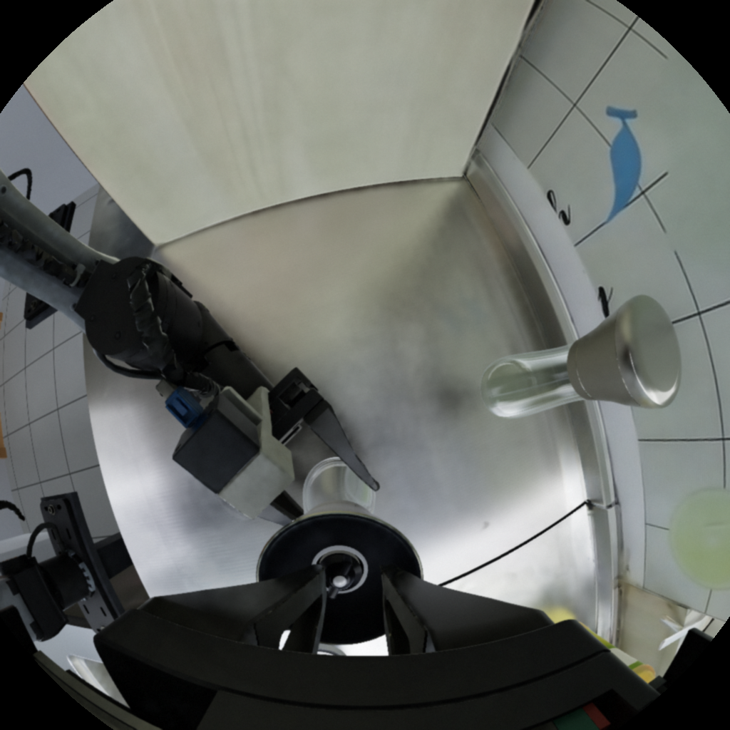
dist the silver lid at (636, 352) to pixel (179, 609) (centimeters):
18
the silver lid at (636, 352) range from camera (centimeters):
11
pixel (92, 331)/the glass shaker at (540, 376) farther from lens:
glass shaker at (540, 376)
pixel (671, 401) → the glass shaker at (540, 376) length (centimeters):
10
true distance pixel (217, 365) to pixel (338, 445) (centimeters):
10
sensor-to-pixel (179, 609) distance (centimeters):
3
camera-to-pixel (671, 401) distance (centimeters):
11
